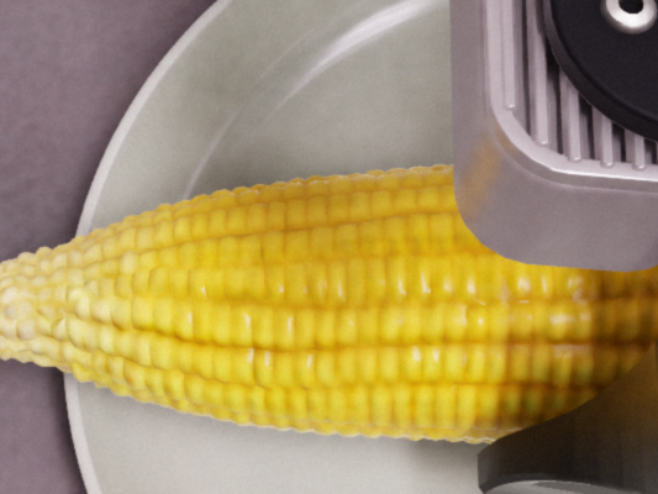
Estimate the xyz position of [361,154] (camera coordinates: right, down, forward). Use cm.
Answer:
(0.7, -2.1, 33.1)

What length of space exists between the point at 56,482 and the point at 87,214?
5.8 cm

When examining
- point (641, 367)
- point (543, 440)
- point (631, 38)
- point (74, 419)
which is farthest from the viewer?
point (74, 419)

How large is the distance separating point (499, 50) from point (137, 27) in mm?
236

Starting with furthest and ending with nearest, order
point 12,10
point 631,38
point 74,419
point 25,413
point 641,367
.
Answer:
1. point 12,10
2. point 25,413
3. point 74,419
4. point 641,367
5. point 631,38

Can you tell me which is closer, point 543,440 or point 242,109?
point 543,440

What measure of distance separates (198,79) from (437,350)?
9.9 cm

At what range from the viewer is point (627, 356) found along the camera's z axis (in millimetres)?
255

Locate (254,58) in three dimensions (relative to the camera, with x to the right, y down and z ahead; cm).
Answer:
(-1.7, -4.2, 33.3)

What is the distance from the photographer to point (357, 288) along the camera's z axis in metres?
0.257

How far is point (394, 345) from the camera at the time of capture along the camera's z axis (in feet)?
0.846

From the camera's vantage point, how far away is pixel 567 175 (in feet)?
0.418

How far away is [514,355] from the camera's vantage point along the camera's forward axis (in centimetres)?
25.6

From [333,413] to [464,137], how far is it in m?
0.131

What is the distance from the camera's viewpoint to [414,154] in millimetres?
330

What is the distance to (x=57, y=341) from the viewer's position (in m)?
0.274

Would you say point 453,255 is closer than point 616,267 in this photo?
No

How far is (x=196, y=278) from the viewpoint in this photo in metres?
0.262

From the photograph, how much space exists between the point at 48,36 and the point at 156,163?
2.28 inches

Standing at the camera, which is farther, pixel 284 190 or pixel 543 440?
pixel 284 190

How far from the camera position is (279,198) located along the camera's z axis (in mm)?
272

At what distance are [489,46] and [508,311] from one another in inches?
5.04

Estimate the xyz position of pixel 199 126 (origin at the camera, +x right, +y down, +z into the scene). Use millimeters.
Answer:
(-29, -27, 329)
